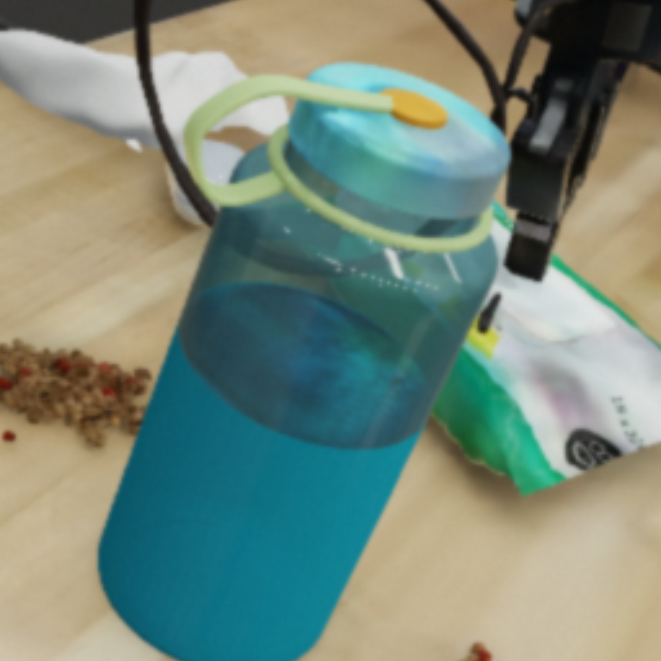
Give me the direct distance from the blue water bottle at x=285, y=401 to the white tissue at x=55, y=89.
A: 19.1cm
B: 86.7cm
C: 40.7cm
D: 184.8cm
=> C: 40.7cm
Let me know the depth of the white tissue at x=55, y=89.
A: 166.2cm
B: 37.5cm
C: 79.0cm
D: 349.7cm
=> C: 79.0cm
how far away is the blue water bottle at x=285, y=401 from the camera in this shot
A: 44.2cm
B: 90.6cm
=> A: 44.2cm
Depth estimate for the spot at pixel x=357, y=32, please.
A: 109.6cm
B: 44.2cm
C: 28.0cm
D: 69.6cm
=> A: 109.6cm
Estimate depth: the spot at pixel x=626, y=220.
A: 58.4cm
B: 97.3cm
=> B: 97.3cm
